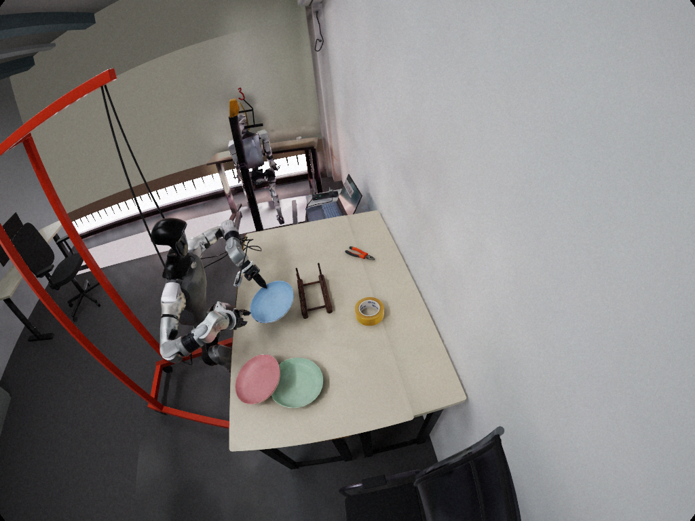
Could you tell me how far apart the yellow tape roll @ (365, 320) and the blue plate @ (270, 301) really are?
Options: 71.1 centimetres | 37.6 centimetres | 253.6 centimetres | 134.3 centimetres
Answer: 37.6 centimetres
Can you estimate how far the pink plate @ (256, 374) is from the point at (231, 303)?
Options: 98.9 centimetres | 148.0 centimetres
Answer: 148.0 centimetres
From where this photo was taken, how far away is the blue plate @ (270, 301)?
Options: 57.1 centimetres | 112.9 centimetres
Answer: 112.9 centimetres
